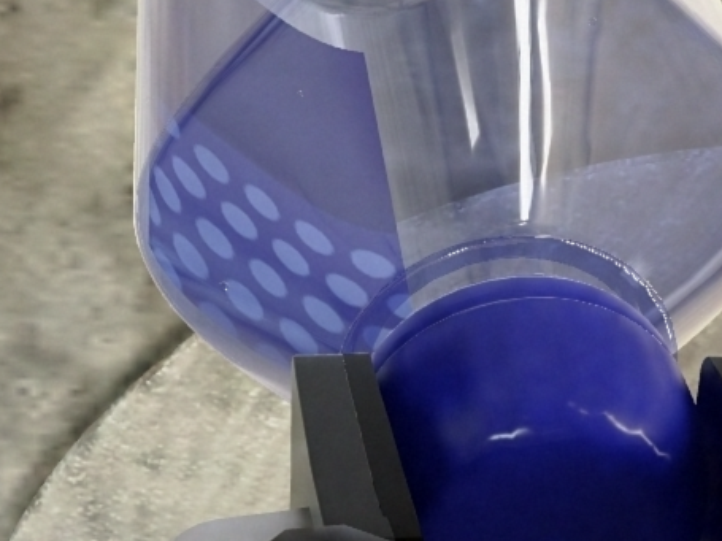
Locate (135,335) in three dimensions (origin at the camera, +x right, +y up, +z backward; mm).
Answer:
(-50, -14, -411)

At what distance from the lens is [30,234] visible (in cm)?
39.4

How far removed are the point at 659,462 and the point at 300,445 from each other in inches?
1.19

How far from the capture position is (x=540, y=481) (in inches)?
6.20

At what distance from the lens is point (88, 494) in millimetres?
431

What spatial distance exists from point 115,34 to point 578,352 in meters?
0.23

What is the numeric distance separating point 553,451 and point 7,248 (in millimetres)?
258

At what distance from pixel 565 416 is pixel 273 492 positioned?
28.4 cm

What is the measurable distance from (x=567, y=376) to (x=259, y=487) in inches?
11.09

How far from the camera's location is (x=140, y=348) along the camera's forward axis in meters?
0.41

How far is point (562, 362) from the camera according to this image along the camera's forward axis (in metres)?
0.16

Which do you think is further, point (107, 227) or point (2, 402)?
point (2, 402)

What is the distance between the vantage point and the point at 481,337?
16.2 centimetres

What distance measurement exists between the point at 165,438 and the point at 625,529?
0.887 feet

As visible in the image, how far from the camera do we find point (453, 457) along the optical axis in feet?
0.51

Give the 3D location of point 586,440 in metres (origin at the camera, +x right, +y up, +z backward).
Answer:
(0.019, -0.014, -0.156)

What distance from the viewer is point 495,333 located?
0.16 m

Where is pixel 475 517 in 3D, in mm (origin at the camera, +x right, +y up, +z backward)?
(10, -21, -159)

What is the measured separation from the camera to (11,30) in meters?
0.37
